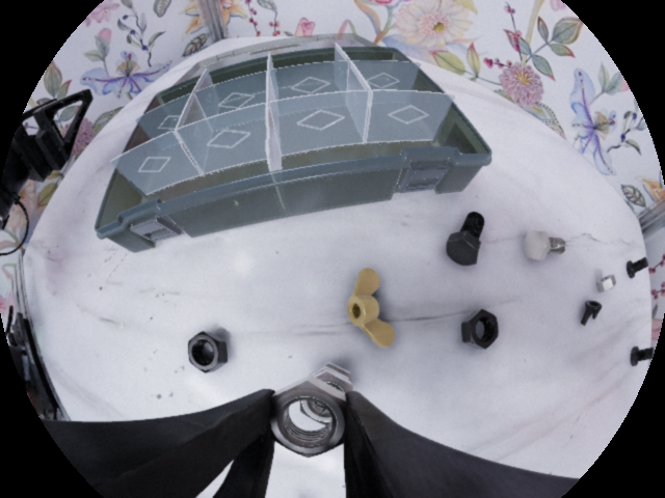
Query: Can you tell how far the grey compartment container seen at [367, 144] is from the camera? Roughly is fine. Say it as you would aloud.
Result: Nineteen centimetres.
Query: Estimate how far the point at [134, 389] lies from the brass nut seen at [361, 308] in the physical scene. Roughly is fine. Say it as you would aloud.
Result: Nineteen centimetres.
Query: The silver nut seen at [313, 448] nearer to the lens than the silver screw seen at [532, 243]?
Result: Yes.
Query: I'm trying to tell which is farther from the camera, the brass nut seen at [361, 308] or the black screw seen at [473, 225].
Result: The black screw.
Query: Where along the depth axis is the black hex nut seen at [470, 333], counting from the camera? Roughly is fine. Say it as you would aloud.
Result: Twelve centimetres.
